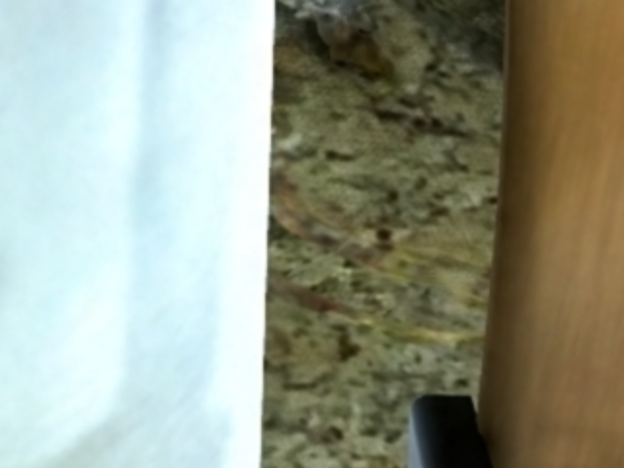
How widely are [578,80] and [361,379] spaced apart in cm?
34.0

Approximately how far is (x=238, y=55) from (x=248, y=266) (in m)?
0.050

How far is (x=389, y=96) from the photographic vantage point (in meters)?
0.575

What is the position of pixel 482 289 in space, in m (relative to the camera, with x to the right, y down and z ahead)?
(0.059, 0.019, 0.499)

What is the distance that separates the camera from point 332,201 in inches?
20.80

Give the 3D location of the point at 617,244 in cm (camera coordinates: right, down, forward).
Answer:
(3.0, 0.1, 14.0)

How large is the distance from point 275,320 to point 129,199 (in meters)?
0.281

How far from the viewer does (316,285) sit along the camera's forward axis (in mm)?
497

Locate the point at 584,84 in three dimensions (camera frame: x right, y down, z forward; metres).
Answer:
(0.025, -0.014, 0.133)

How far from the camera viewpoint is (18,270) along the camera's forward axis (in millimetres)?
199

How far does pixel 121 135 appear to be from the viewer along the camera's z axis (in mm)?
197

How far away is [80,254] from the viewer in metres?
0.205

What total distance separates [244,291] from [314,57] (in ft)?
1.140

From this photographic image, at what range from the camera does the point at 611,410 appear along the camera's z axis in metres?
0.149

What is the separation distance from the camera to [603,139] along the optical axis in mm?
135

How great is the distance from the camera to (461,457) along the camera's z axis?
0.148 m
